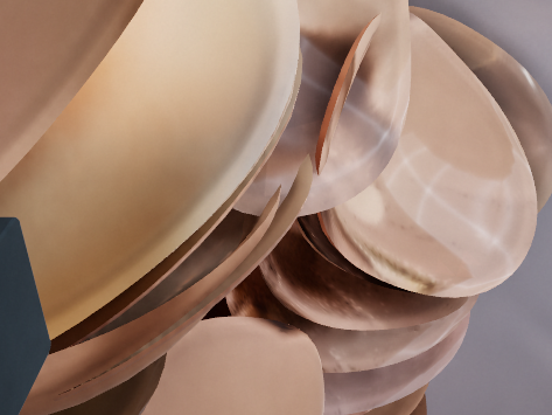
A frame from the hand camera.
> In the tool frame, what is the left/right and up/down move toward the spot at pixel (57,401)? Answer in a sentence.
Shift it 7.1 cm to the left and 8.0 cm down.
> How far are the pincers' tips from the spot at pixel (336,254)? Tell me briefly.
16.7 cm away.
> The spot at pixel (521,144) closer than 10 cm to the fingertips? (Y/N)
N
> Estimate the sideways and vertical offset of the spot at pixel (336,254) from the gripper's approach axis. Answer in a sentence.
In the tool frame, pointing the fingers straight at the spot at pixel (336,254) calls for a shift of 0.6 cm to the left and 10.8 cm down.
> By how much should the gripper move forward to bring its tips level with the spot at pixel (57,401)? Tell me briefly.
Roughly 3.9 cm ahead of the tips.
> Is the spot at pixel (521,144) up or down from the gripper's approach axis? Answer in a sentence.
In the end effector's frame, the vertical direction toward the spot at pixel (521,144) is down.
